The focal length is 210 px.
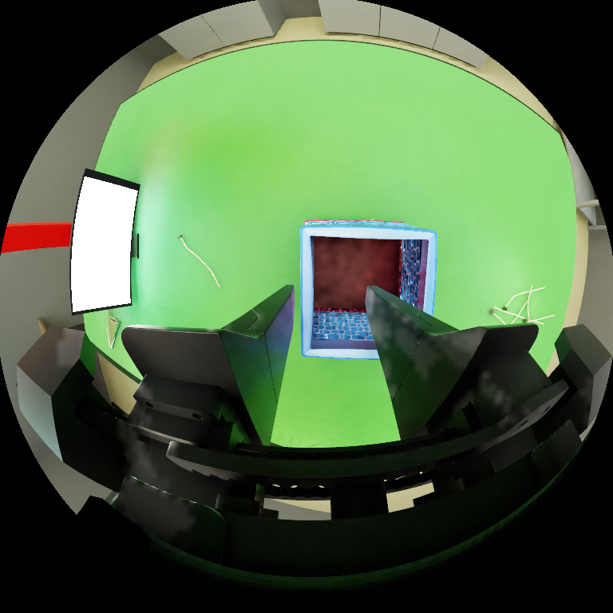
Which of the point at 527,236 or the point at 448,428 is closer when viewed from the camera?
the point at 448,428

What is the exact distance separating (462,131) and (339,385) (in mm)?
470

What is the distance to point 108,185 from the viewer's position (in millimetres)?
239

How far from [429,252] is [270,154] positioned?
276mm

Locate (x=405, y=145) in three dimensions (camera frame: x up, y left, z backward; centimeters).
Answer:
(23.4, -14.3, -22.6)

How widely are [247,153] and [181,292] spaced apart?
26.2cm

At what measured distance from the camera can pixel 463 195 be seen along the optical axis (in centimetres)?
22.4

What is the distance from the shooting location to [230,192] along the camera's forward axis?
28.7 cm

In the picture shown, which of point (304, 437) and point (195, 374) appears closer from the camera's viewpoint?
point (195, 374)

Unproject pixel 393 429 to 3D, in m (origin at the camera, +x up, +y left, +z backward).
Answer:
(-0.220, -0.154, -0.316)

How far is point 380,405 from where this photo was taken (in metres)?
0.311

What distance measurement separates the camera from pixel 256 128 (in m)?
0.257

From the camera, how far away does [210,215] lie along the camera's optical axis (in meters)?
0.300

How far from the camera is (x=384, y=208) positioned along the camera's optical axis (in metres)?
0.254

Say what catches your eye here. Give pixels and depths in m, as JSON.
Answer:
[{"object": "flat rectangular panel", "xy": [97, 223], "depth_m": 0.240}]

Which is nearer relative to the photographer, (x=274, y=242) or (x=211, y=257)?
(x=274, y=242)

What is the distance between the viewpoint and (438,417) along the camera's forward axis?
51mm

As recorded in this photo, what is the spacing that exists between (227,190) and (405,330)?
13.02 inches
